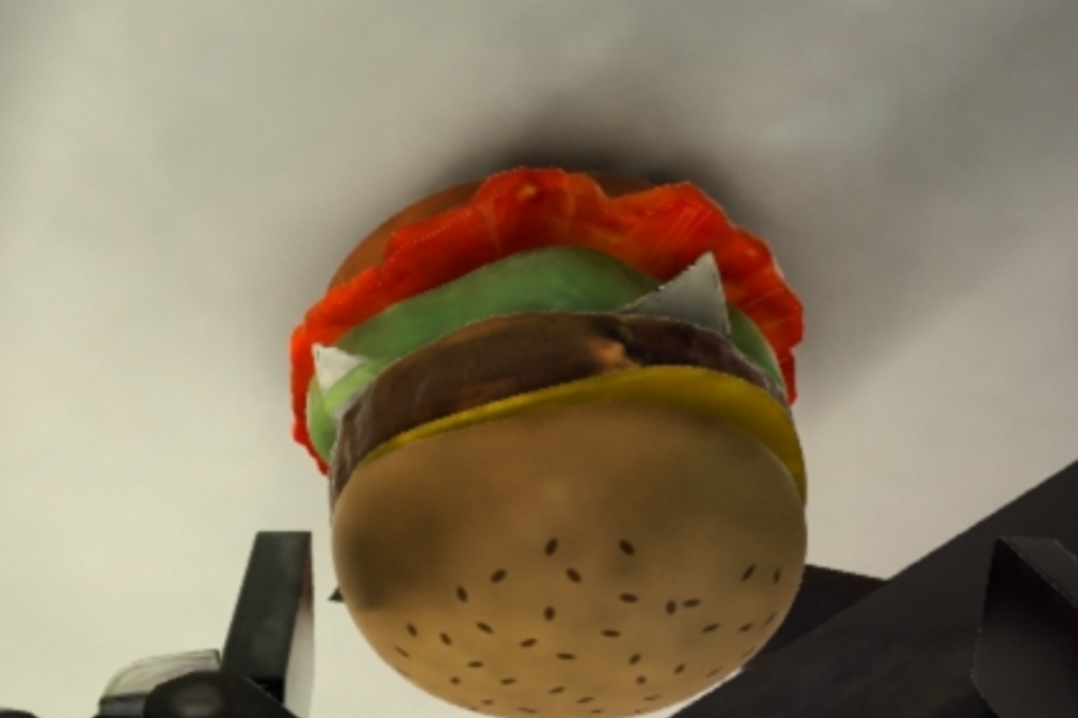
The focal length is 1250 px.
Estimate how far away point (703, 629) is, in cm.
15.5
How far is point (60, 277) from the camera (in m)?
0.194
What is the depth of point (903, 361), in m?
0.212
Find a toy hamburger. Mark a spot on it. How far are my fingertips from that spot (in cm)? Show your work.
Where the fingertips would meet: at (629, 559), depth ≈ 17.2 cm
Toy hamburger: at (611, 545), depth ≈ 14.5 cm
Ahead = object depth - fingertip depth = 14.5 - 17.2 = -2.7 cm
Right of the fingertips ≈ -0.7 cm
Down from the fingertips ≈ -0.5 cm
Total distance = √(ahead² + right² + down²) = √((-2.7)² + (-0.7)² + (-0.5)²) = 2.8 cm
